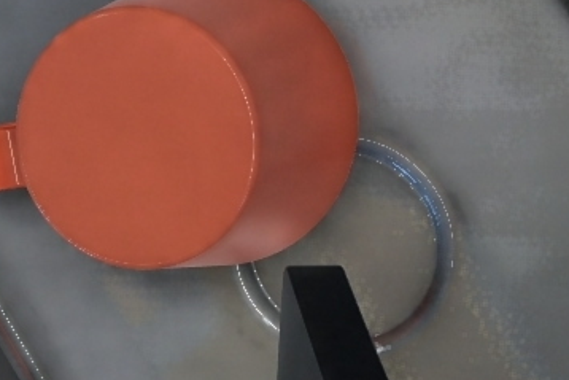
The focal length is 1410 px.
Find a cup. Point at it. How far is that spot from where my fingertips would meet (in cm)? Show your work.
Where the fingertips would meet: at (4, 296), depth ~ 16.8 cm
Cup: at (256, 132), depth ~ 22.9 cm
Forward = object depth - fingertip depth = 22.9 - 16.8 = 6.1 cm
Right of the fingertips ~ 3.8 cm
Down from the fingertips ~ -2.3 cm
Total distance = sqrt(forward**2 + right**2 + down**2) = sqrt(6.1**2 + 3.8**2 + (-2.3)**2) = 7.5 cm
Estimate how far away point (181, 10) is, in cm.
23.5
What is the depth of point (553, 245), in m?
0.252
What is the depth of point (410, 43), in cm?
25.7
